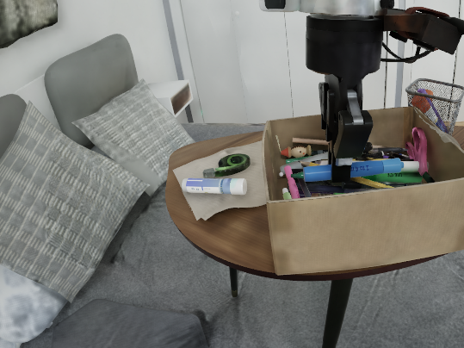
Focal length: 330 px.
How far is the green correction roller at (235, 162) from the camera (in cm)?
57.8
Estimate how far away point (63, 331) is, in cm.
73.2
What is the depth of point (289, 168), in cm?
43.9
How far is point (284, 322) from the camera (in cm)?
79.0
